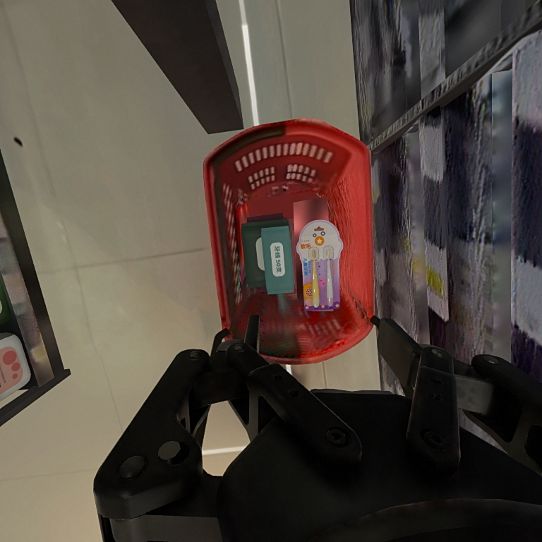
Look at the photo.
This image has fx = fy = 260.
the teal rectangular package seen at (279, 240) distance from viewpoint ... 646 mm.
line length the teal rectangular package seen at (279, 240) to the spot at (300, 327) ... 230 mm.
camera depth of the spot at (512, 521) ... 32 mm.
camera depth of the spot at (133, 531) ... 60 mm.
